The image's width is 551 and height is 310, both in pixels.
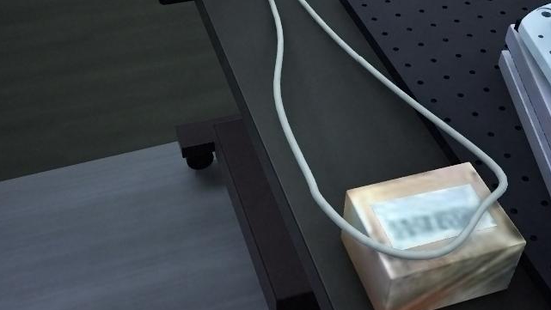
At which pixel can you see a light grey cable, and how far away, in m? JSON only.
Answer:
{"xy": [485, 206], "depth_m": 0.429}

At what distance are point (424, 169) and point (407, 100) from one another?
59 millimetres

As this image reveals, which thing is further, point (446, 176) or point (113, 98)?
point (113, 98)

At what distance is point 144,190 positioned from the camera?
4.821 feet

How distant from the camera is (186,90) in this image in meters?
1.701

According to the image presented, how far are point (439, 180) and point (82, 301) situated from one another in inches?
38.66

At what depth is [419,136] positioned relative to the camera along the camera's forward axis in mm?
555

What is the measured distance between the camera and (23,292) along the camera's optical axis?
50.79 inches

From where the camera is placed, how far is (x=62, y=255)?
4.427 feet

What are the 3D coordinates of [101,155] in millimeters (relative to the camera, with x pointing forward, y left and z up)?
(1542, 390, 0)

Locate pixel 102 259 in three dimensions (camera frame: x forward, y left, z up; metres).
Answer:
(1.342, 0.336, -0.204)

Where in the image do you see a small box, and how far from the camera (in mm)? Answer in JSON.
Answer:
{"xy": [455, 277], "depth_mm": 417}

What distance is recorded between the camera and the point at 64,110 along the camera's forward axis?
5.400 ft

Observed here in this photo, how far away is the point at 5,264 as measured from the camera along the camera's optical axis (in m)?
1.333

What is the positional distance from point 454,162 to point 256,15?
0.264 meters

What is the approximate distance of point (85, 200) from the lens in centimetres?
144.8

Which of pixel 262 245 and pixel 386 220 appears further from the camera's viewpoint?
pixel 262 245

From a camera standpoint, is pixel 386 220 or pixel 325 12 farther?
pixel 325 12

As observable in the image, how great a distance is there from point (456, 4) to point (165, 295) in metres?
0.834
